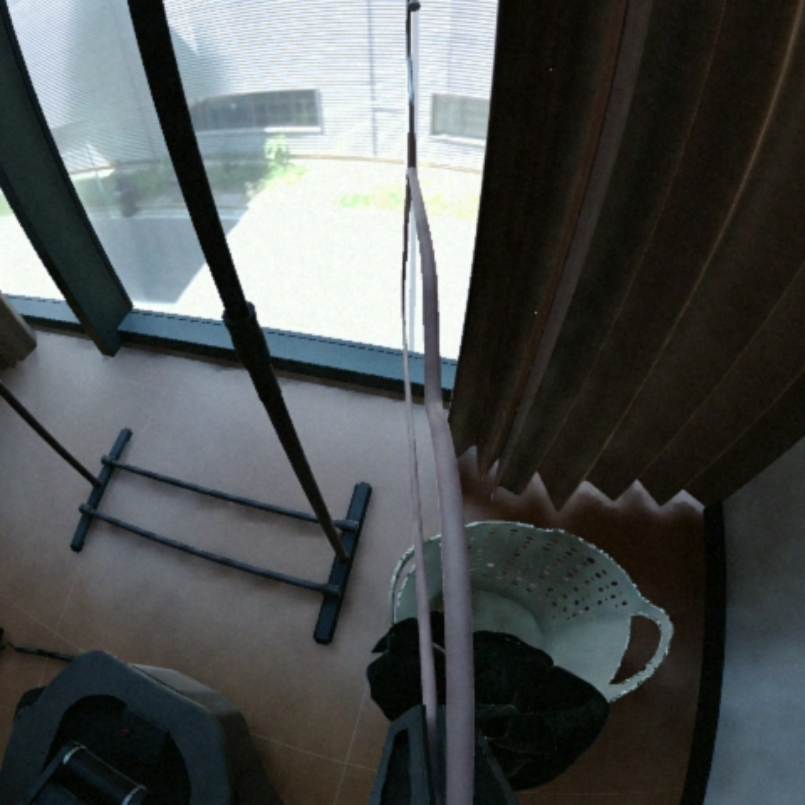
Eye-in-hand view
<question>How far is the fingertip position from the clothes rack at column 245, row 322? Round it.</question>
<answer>around 0.31 metres</answer>
